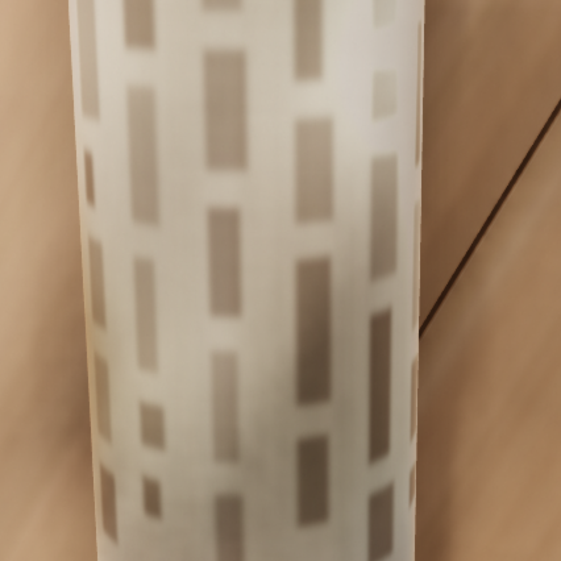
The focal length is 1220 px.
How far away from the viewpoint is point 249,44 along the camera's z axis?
0.145m

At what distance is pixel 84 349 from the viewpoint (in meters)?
0.209

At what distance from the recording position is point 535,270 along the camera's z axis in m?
0.205

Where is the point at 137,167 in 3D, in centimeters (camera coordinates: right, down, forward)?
(-1.8, -1.4, 15.4)

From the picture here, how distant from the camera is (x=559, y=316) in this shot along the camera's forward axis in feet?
0.681

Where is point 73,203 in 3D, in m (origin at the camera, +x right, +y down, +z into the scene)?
(-0.034, -0.013, 0.202)

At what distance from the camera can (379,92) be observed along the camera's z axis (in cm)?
15.4

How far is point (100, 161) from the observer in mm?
159

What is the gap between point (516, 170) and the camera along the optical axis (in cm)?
20.3

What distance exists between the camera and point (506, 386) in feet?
0.693

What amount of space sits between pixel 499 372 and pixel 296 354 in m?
0.064

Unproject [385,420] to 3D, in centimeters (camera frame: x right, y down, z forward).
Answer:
(1.4, 1.9, 16.9)

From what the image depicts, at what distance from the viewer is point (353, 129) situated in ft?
0.500
